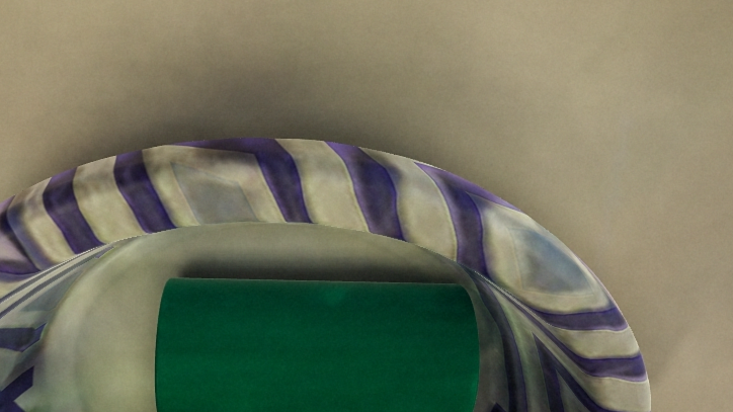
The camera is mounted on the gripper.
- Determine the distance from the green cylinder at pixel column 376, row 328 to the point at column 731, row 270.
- around 8.4 centimeters
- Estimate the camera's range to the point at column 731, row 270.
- around 16.1 centimeters
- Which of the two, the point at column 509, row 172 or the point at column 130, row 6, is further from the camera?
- the point at column 509, row 172
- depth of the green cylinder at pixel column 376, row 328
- around 13.2 centimeters
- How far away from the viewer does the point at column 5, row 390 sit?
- around 14.0 centimeters
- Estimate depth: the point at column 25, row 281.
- around 10.6 centimeters
